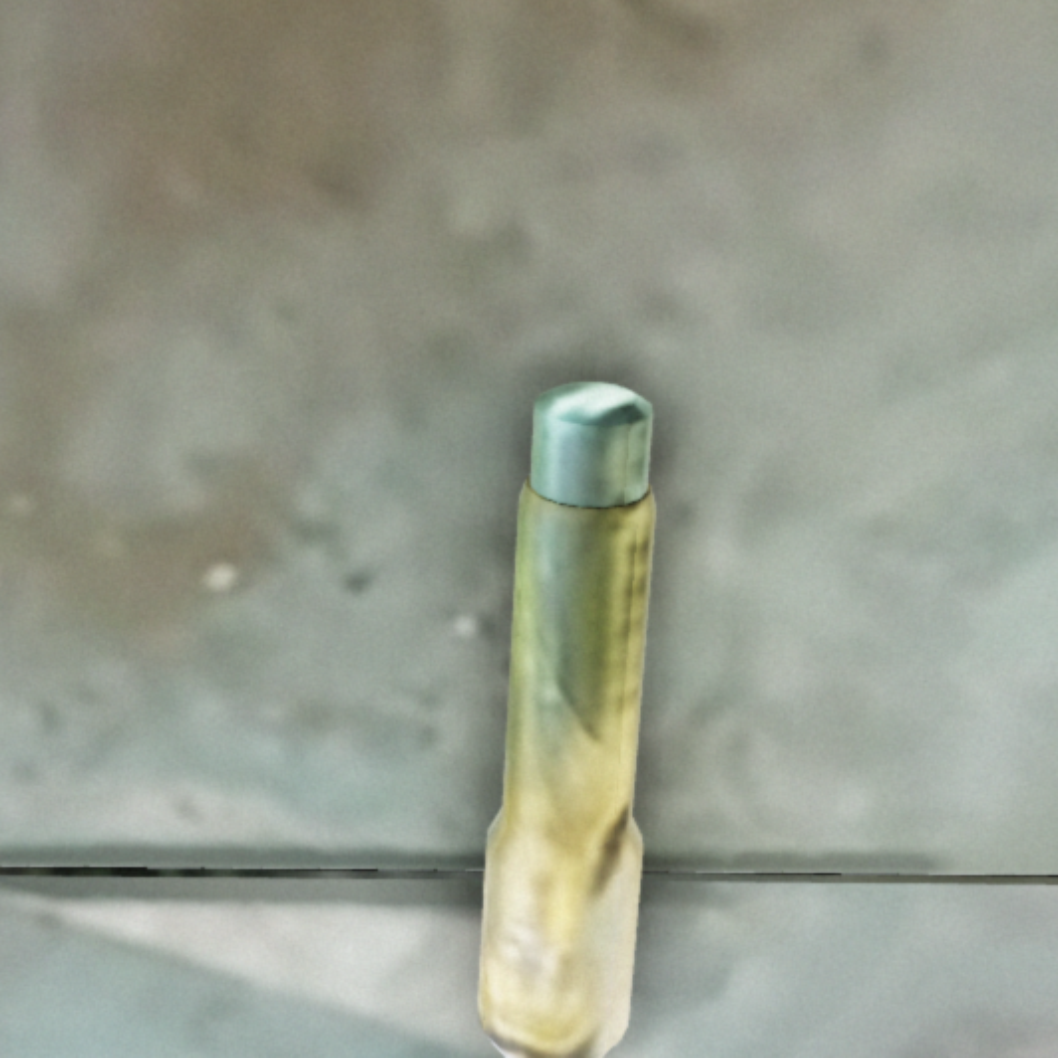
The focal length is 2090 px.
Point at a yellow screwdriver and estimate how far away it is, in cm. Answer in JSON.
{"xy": [565, 653], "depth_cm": 19.9}
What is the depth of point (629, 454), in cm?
19.3
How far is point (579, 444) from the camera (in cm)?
19.2
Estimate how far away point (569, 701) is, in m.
0.200
